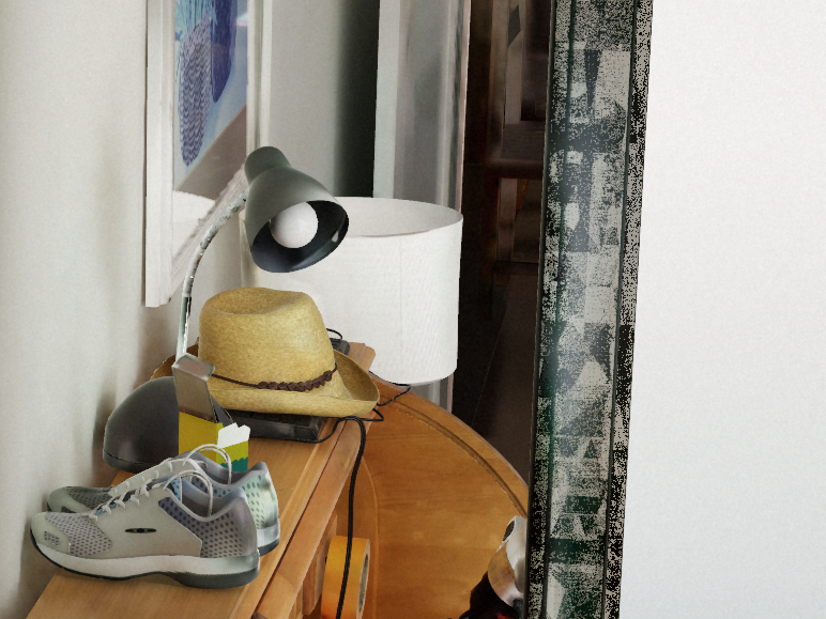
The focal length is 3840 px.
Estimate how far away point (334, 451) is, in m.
4.938
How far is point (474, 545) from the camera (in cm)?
528.5
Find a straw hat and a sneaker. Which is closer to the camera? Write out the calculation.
Straw hat: at (248, 359), depth ≈ 487.0 cm
Sneaker: at (179, 548), depth ≈ 425.9 cm
Compare the depths: 425.9 < 487.0
Closer to the camera: sneaker
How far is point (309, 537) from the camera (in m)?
4.624
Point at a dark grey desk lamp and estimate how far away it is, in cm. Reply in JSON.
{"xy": [290, 212], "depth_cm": 449.4}
